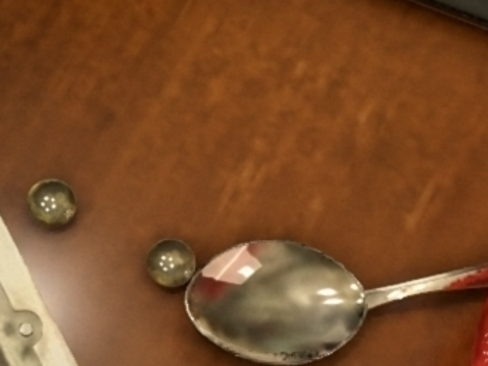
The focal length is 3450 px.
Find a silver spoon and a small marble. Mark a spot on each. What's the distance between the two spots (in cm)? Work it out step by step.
Silver spoon: pixel (260, 321), depth ≈ 117.0 cm
Small marble: pixel (53, 201), depth ≈ 116.6 cm
Gap in the image plane ≈ 8.1 cm
Depth gap = 117.0 - 116.6 = 0.4 cm
Total distance = sqrt(gap in the image plane^2 + depth gap^2) = sqrt(8.1^2 + 0.4^2) = 8.1 cm
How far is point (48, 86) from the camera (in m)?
1.188
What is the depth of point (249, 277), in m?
1.172
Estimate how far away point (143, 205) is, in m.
1.180
